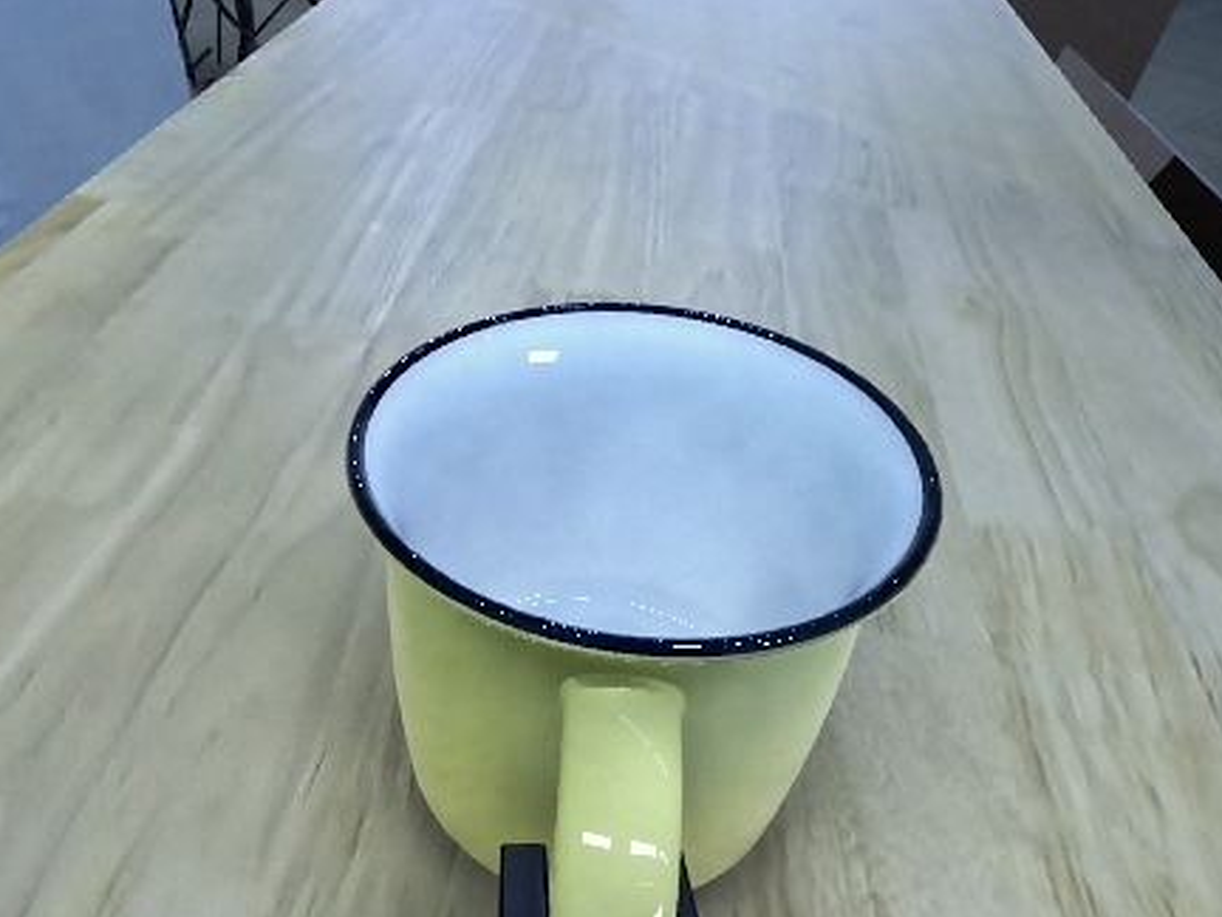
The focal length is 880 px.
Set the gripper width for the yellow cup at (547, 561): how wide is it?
Probably around 8.9 centimeters.

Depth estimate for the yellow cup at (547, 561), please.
Approximately 21.6 centimeters.

